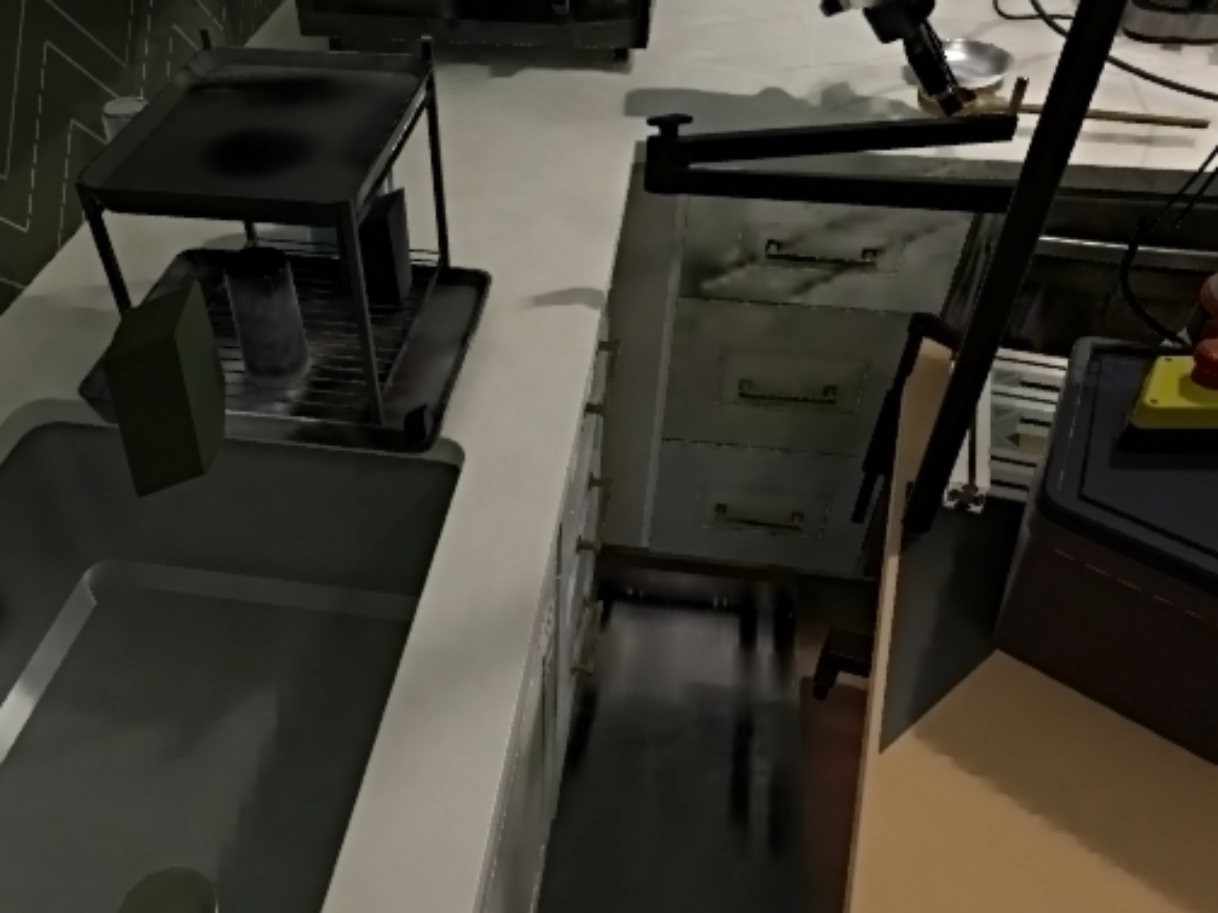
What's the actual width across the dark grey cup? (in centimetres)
~5.8 cm.
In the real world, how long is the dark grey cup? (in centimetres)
~12.2 cm.
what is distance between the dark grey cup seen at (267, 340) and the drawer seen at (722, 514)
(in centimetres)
~108.6 cm.
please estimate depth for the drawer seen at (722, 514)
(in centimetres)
~181.0 cm.
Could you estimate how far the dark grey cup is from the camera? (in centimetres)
~91.2 cm.
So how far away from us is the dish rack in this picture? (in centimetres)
~100.3 cm.
